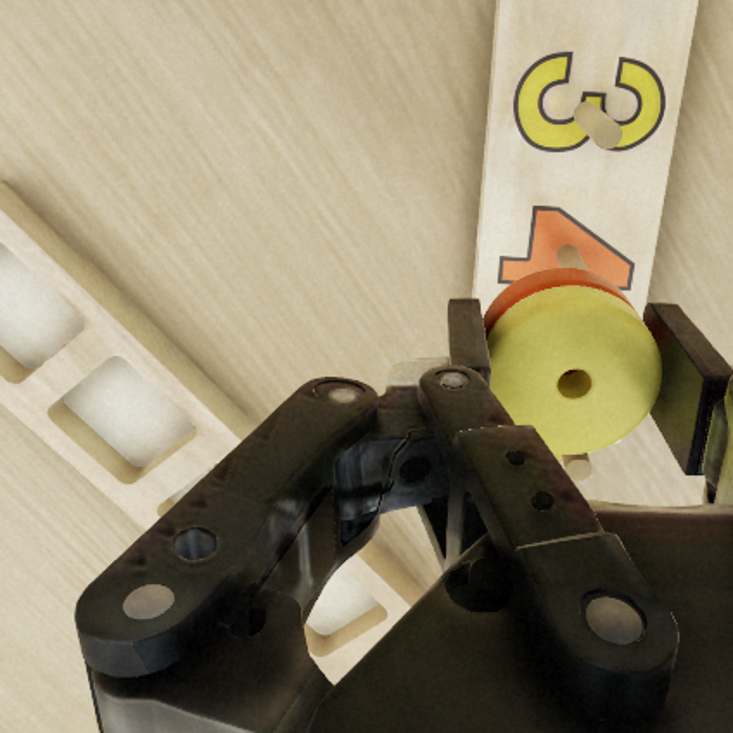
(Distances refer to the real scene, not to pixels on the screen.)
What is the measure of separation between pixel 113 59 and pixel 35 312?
0.09 m

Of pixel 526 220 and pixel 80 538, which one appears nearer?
pixel 526 220

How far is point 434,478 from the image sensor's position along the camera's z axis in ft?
0.41

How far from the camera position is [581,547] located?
0.08 meters

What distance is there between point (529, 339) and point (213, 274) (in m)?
0.13

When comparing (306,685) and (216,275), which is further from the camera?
(216,275)

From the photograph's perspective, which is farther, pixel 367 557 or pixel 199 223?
pixel 367 557

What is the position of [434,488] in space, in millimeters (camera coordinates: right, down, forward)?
(12, 20, 126)

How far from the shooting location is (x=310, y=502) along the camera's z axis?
0.349 ft

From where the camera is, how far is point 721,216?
0.22 metres

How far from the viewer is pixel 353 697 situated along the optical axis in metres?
0.07

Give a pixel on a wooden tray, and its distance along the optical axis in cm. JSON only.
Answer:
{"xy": [85, 389], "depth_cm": 26.3}

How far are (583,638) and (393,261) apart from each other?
0.18 m

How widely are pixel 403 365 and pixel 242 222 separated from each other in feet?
0.38

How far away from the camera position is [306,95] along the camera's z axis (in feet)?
0.71

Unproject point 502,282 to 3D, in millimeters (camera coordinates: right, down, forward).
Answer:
(42, -26, 223)

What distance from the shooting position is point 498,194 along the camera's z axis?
211 millimetres

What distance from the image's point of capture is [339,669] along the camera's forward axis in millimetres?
297
